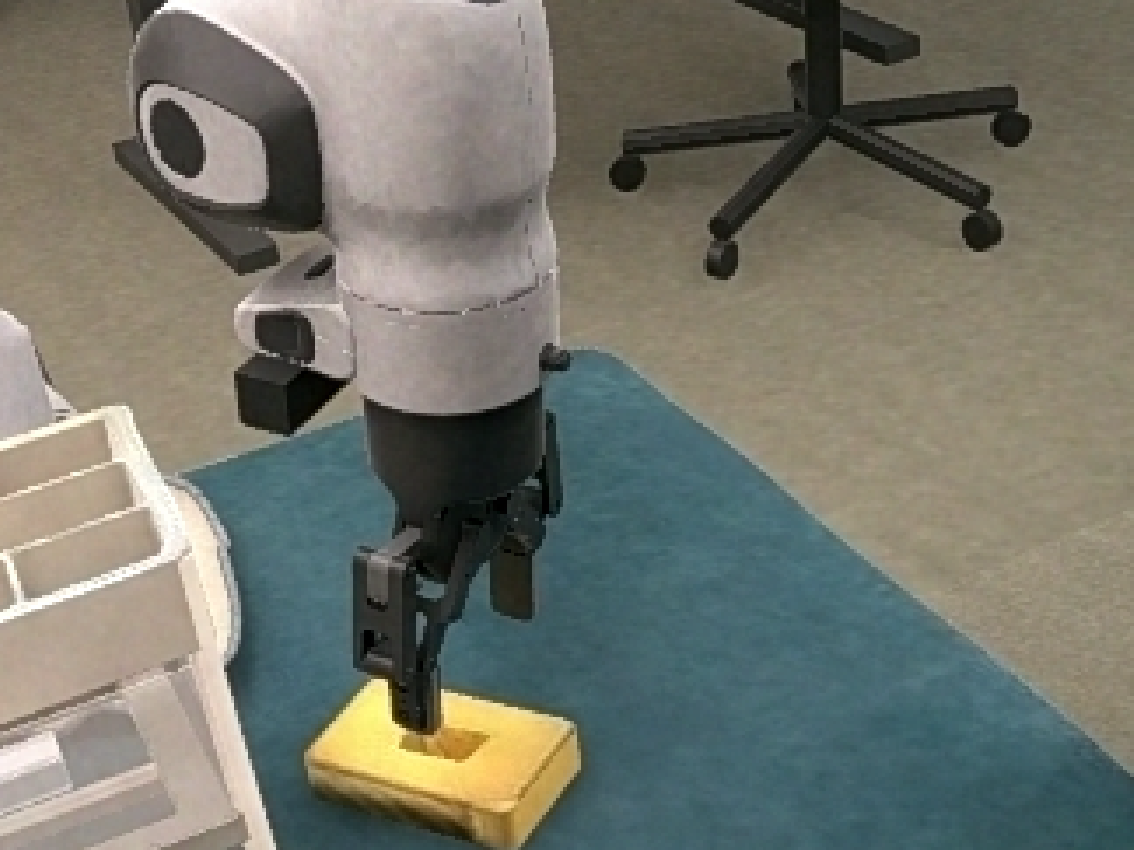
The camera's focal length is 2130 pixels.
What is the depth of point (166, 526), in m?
0.771
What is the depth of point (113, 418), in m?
0.845
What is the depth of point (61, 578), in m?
0.784
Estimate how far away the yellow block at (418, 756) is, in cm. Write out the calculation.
Real size ~ 11.9 cm
Opposite edges: (322, 732), (559, 791)
Size in pixels = sqrt((559 - 322)**2 + (791 - 732)**2) = 244 px
Depth = focal length * real size / size in pixels = 2130 * 11.9 / 244 = 103.9 cm
